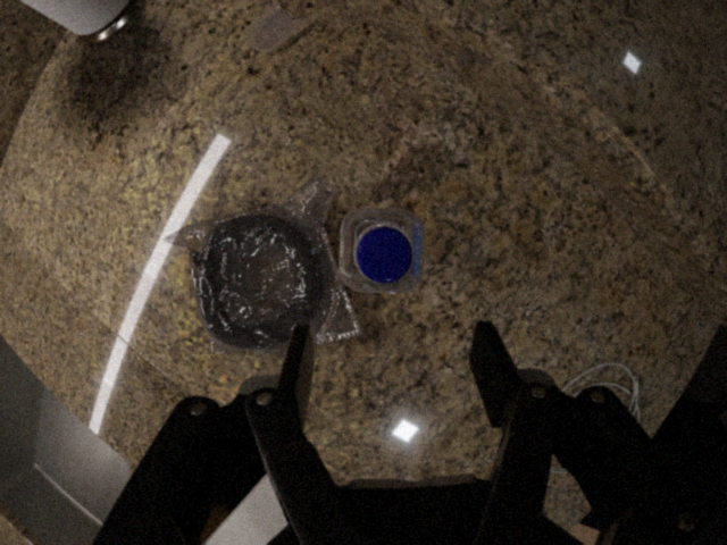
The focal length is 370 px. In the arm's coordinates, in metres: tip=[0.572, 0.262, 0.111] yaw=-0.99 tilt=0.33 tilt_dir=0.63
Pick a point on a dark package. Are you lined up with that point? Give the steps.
Dark package: at (287, 248)
Spot straight below the gripper: (383, 293)
Gap right in the picture ≈ -0.088 m
Gap up in the picture ≈ 0.025 m
Picture right, in the arm's axes = (cos(yaw), sin(yaw)) = (cos(-0.99), sin(-0.99)) = (0.549, -0.836)
Picture up, in the arm's axes = (-sin(yaw), cos(yaw)) = (0.836, 0.549)
Move = gap right · picture right + gap up · picture up = -0.088 · (0.549, -0.836) + 0.025 · (0.836, 0.549) = (-0.027, 0.087) m
Target = tip + move = (0.572, 0.262) + (-0.027, 0.087) = (0.545, 0.349) m
Length of the move = √((-0.027)² + 0.087²) = 0.091 m
Lined up (within 0.02 m)? 0.091 ≥ 0.02, so no
